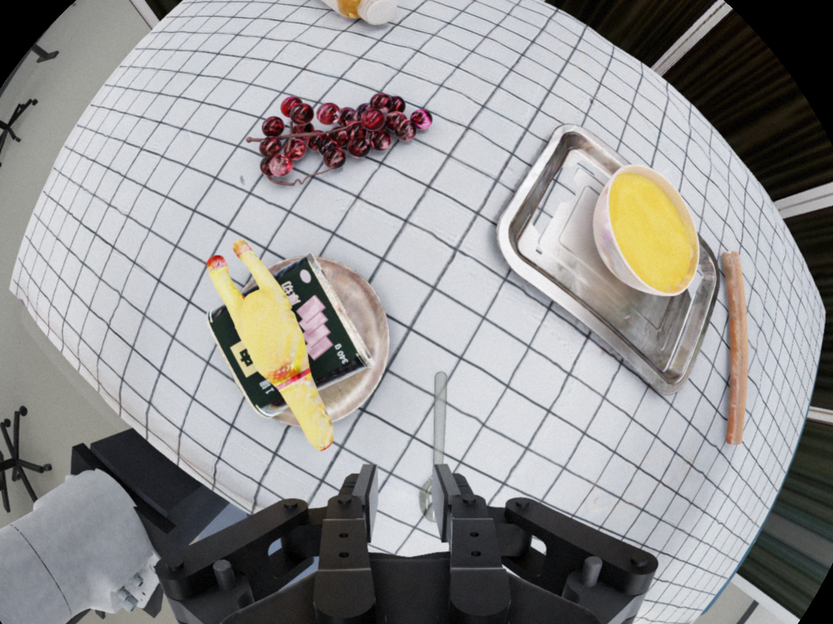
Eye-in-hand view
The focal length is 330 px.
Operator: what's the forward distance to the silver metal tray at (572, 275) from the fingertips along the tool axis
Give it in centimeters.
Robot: 12.0 cm
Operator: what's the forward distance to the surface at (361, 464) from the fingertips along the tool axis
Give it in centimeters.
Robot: 12.3 cm
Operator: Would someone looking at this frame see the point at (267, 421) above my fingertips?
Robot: yes
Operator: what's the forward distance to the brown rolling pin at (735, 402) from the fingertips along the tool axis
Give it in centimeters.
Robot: 10.9 cm
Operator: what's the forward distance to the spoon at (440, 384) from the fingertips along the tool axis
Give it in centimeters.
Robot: 12.0 cm
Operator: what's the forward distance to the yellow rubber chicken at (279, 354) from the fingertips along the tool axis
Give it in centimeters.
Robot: 4.1 cm
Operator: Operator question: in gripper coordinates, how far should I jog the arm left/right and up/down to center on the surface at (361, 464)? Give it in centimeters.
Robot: left: 3.5 cm, then down: 3.6 cm
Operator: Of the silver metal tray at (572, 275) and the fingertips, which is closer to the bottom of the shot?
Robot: the fingertips
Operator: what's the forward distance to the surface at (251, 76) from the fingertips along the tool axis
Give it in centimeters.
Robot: 11.6 cm
